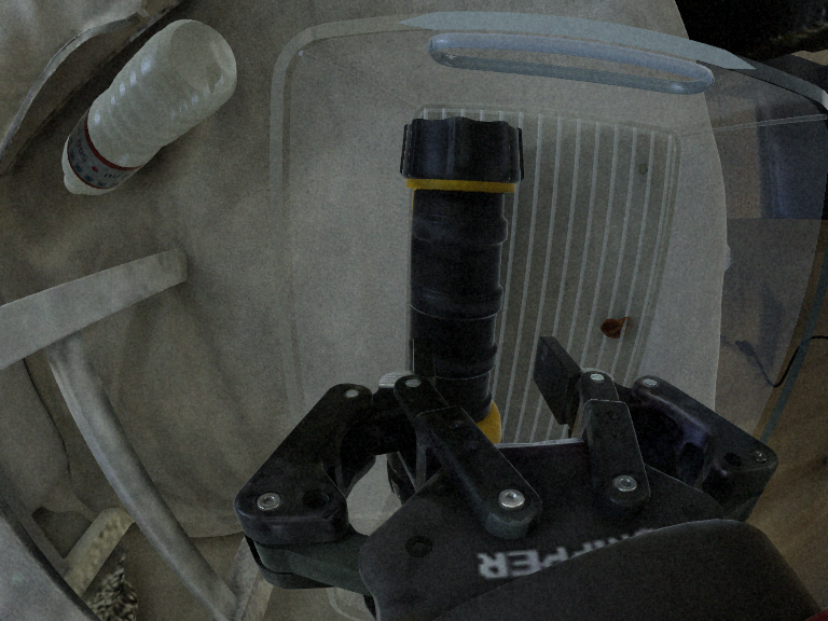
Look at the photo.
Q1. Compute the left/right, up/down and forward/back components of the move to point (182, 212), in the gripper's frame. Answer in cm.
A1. left: 19.6 cm / up: 6.0 cm / forward: 10.8 cm

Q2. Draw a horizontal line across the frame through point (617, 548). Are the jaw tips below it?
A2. no

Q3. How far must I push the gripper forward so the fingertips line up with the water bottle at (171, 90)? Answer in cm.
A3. 3.3 cm

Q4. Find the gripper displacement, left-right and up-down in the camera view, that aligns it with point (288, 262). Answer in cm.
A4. left: 11.1 cm / up: 2.2 cm

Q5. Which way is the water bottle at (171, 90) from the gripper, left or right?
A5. left

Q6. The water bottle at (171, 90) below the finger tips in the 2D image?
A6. no

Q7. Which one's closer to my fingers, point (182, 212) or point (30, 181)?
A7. point (182, 212)

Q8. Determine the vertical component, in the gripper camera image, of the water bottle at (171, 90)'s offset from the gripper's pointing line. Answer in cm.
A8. up: 13.0 cm

